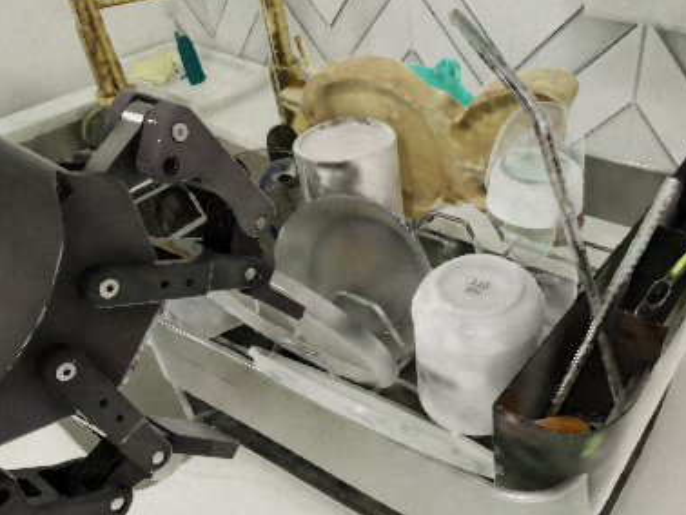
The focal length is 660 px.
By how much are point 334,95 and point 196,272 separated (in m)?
0.391

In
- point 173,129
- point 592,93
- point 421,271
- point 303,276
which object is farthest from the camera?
point 592,93

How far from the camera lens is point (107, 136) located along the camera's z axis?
209 mm

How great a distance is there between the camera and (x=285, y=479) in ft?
1.550

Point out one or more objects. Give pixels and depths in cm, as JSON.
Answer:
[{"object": "bent rod", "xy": [554, 173], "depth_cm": 30.6}, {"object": "brass tap", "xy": [282, 62], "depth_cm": 88.0}, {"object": "long straight rod", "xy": [641, 243], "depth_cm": 33.3}]

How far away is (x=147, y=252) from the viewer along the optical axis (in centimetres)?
21.2

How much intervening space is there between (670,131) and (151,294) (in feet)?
1.908

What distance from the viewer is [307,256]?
20.34 inches

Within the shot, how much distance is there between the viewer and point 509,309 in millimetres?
359

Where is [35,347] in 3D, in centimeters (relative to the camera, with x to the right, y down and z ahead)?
(-8.2, 2.5, 19.2)

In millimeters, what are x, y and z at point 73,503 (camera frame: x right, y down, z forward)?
(-83, 77, 214)

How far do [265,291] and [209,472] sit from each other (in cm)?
28.1

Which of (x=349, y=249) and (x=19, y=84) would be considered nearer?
(x=349, y=249)

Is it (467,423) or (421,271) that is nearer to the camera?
(467,423)

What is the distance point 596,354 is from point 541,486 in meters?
0.095

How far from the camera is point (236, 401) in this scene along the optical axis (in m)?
0.422

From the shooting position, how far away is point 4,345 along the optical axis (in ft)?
0.515

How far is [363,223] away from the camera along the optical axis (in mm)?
491
